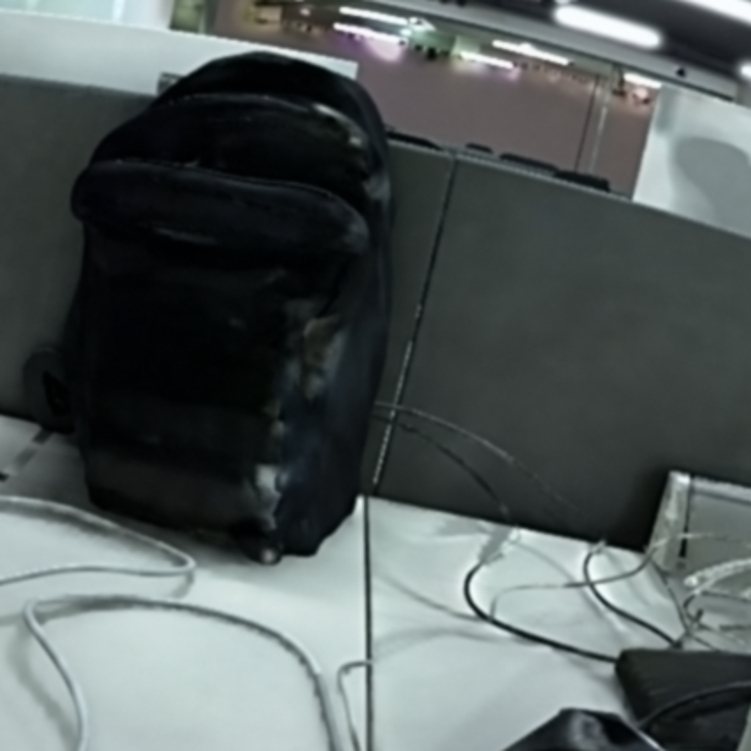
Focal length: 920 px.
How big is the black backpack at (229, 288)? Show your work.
Physical size ≈ 45.8 cm
Endpoints: (164, 527), (293, 58)
Apparent size = √((293 − 164)² + (527 − 58)²) = 486 px
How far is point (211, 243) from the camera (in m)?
0.798
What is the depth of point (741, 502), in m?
1.004
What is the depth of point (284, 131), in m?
0.785
